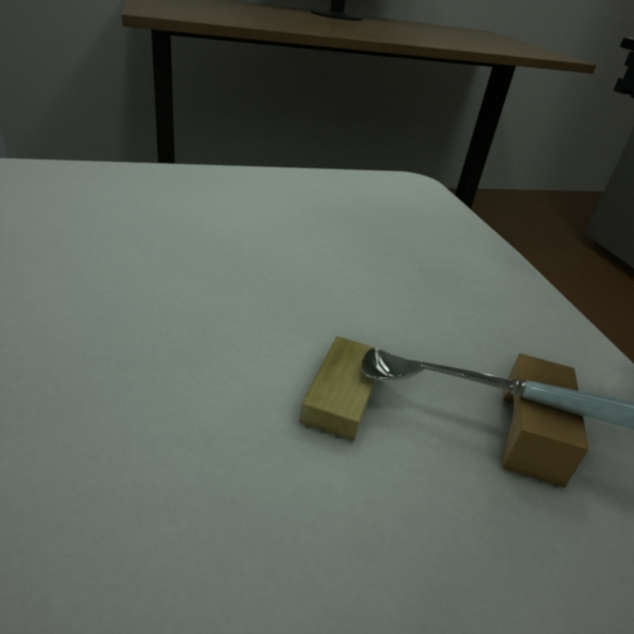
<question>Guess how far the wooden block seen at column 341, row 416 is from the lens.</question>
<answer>About 23.9 centimeters.</answer>
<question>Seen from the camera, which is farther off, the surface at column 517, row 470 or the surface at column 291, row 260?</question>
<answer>The surface at column 291, row 260 is further.</answer>
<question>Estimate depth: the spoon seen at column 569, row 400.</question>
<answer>Looks like 23.6 centimeters.</answer>
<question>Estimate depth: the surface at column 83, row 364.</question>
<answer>26.5 centimeters or so.</answer>
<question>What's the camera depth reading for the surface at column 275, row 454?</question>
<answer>About 23.4 centimeters.</answer>
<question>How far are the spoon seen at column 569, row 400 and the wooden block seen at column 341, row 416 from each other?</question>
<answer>I get 10.3 centimeters.</answer>
